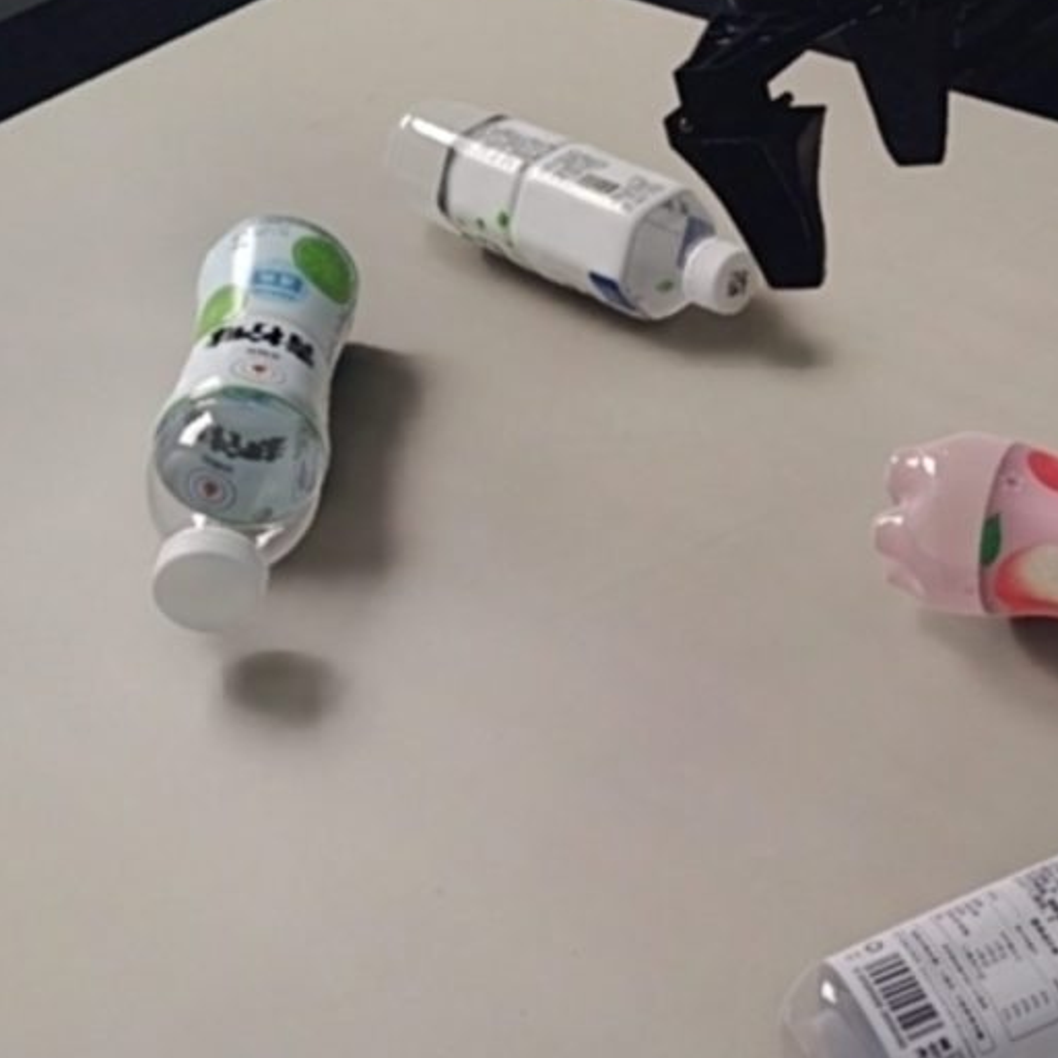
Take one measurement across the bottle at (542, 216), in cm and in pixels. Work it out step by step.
Physical span ~ 6.4 cm
Edge pixels: (521, 265), (576, 140)
Span in pixels = sqrt((576 - 521)**2 + (265 - 140)**2) = 137 px
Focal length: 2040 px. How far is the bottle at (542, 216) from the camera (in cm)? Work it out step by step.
Distance from the camera = focal length * physical span / span in pixels = 2040 * 6.4 / 137 = 95.3 cm
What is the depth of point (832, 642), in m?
0.741
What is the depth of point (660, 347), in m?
0.908
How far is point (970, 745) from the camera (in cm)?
69.2
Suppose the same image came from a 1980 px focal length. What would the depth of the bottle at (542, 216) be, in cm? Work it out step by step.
Distance from the camera = focal length * physical span / span in pixels = 1980 * 6.4 / 137 = 92.5 cm
